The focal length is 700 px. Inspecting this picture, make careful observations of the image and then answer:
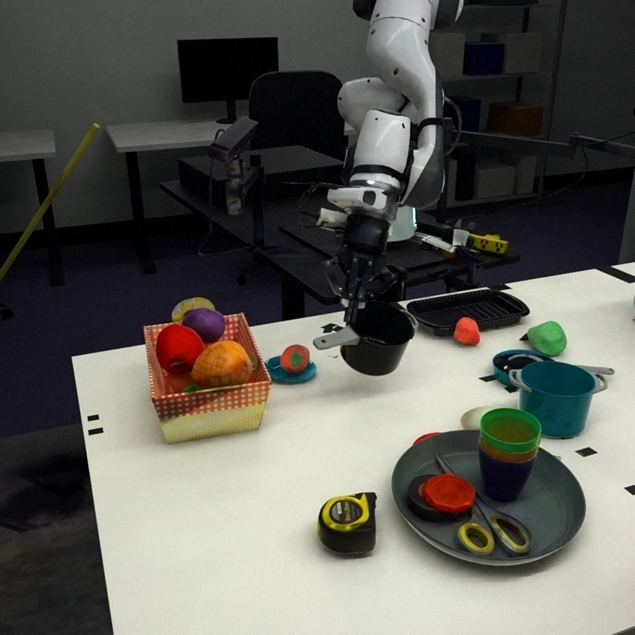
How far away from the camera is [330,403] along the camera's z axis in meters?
1.201

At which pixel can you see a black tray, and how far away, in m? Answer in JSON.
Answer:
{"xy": [432, 314], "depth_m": 1.531}

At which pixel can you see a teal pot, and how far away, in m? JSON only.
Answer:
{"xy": [545, 381], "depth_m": 1.173}

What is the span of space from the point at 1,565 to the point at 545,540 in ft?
5.292

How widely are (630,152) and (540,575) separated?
1064 mm

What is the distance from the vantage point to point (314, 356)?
1.358 m

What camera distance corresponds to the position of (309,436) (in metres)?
1.111

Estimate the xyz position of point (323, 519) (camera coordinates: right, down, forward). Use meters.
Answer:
(0.007, 0.250, 0.867)

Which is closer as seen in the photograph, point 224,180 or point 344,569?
point 344,569

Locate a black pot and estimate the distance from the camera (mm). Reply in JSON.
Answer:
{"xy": [386, 350], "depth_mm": 1135}

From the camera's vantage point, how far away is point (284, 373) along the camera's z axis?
4.246 feet

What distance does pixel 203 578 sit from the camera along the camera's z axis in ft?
2.754

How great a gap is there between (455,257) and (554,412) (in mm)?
753

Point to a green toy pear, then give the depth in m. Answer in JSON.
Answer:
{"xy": [548, 334], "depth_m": 1.323}

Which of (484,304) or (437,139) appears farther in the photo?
(484,304)

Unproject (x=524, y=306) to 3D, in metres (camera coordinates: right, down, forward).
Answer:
(0.441, -0.023, 1.492)

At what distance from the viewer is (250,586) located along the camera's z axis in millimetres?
828

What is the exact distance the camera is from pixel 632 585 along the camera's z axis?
82.3 cm

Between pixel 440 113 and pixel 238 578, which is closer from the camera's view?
pixel 238 578

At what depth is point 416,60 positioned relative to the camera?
1235 mm

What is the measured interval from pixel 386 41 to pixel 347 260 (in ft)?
1.329
